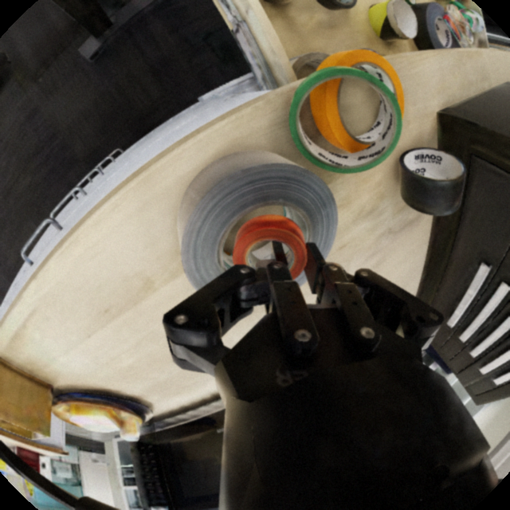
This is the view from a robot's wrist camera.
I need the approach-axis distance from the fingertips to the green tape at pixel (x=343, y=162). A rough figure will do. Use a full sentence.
Moving straight along its axis, the tool tip reaches the level of the green tape at pixel (x=343, y=162) after 4 cm.
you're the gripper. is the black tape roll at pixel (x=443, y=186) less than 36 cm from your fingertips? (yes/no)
Yes.
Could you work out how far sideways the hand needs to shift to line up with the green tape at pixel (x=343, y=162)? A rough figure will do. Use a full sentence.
To be in line with the green tape at pixel (x=343, y=162), the fingertips should slide 5 cm to the right.
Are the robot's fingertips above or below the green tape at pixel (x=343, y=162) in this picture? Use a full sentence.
In the picture, the robot's fingertips are below the green tape at pixel (x=343, y=162).
